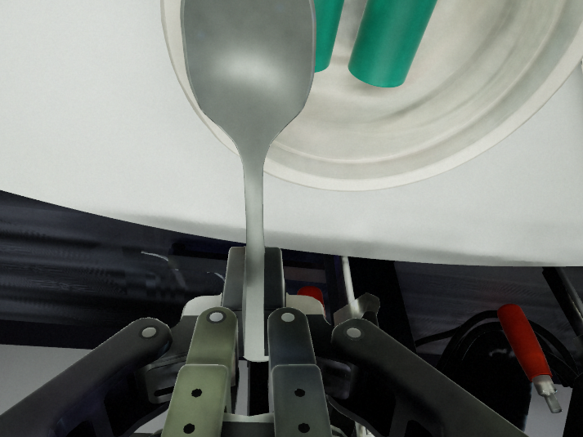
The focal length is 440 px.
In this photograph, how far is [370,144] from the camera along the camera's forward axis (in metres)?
0.22

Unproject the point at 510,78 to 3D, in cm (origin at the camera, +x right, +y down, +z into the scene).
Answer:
(9.0, -5.8, 18.8)

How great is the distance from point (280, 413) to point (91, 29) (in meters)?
0.20

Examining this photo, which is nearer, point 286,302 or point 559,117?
point 286,302

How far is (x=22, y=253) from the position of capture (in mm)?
1460

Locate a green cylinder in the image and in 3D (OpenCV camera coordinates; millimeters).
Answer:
(387, 55), at (41, -71, 194)

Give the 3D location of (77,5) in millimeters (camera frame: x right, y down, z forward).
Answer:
(-101, -101, 203)

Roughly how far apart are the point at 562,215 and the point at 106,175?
12.38 inches

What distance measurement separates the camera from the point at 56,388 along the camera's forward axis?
103 mm

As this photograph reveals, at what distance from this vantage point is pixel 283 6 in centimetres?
11.0

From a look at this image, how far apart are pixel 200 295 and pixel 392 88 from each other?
5.069 ft

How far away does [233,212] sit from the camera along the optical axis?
1.004ft

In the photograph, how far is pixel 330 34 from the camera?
19.0 cm

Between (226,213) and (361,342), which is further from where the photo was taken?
(226,213)

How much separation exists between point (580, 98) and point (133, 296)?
1651 millimetres

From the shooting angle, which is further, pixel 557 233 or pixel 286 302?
pixel 557 233

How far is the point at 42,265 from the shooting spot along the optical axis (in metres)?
1.51

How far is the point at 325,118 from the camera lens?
22.8 cm
